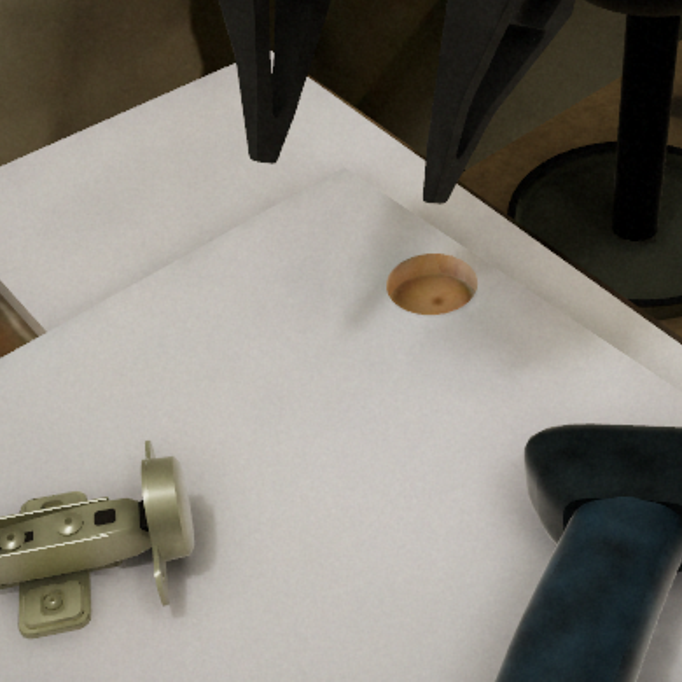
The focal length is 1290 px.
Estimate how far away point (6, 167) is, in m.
0.584
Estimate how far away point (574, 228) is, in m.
1.624
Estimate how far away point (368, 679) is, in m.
0.378
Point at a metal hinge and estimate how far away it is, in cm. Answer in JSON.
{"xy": [20, 548], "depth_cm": 39.5}
